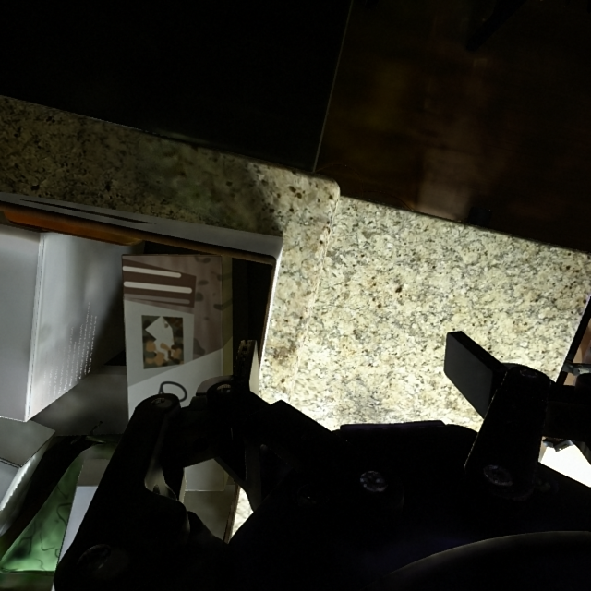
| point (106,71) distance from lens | 51 in. |
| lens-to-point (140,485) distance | 3 in. |
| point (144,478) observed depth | 3 in. |
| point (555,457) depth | 28 in. |
